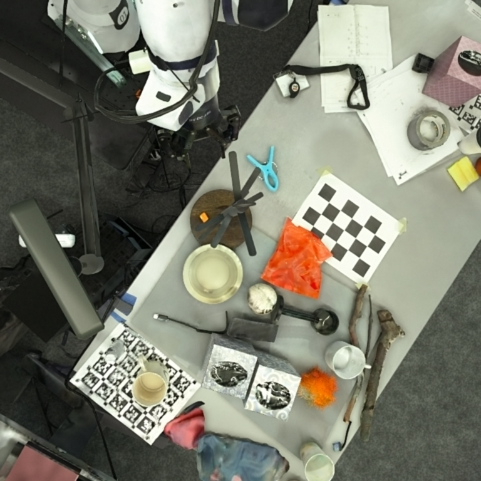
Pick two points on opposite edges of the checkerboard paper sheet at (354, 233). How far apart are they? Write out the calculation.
Actual span ≈ 27.7 cm
Opposite edges: (305, 199), (384, 255)
Span in pixels = √((384 − 305)² + (255 − 199)²) = 97 px
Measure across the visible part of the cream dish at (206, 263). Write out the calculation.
Actual span ≈ 15.8 cm
Opposite edges: (182, 274), (242, 274)
Span in pixels = 242 − 182 = 60 px
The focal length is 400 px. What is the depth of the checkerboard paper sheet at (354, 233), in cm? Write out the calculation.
Depth = focal length × actual span ÷ span in pixels = 400 × 27.7 ÷ 97 = 114.2 cm
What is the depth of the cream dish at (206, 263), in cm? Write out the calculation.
Depth = focal length × actual span ÷ span in pixels = 400 × 15.8 ÷ 60 = 105.3 cm
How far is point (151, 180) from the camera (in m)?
1.819
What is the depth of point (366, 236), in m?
1.139
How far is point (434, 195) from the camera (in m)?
1.161
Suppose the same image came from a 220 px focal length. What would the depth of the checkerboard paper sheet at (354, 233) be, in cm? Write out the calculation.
Depth = focal length × actual span ÷ span in pixels = 220 × 27.7 ÷ 97 = 62.8 cm
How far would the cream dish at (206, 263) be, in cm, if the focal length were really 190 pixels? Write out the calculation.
Depth = focal length × actual span ÷ span in pixels = 190 × 15.8 ÷ 60 = 50.0 cm
